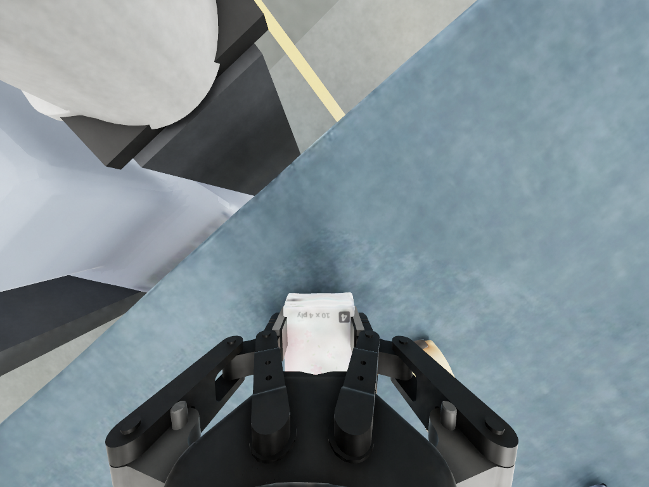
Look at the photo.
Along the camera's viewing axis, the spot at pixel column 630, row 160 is 17.1 centimetres out.
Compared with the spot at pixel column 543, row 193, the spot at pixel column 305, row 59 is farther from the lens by 65.7 centimetres.
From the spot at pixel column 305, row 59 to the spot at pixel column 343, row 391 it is 112.9 centimetres.
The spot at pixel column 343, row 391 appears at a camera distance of 7.2 centimetres.
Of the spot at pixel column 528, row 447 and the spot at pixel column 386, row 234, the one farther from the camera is the spot at pixel column 528, row 447.
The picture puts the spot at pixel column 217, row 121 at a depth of 18.7 centimetres.
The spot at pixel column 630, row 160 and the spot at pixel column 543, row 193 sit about 7.6 centimetres from each other.
